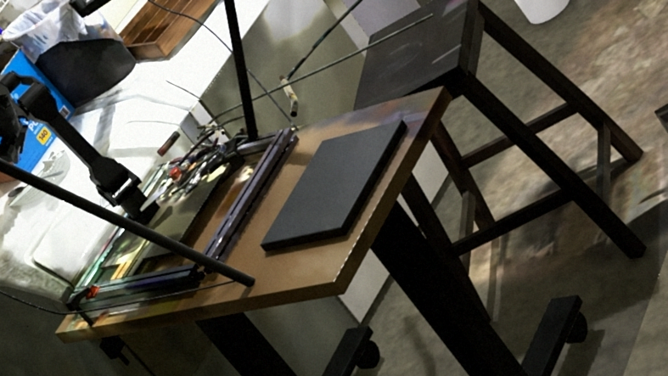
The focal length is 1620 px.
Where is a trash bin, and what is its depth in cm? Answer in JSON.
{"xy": [68, 52], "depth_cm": 438.4}
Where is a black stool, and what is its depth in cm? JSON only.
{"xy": [440, 45], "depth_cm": 395.1}
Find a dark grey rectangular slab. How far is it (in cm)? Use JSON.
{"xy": [333, 204], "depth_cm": 341.0}
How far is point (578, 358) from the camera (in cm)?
394.8
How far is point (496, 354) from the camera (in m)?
3.694
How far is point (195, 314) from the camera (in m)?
3.538
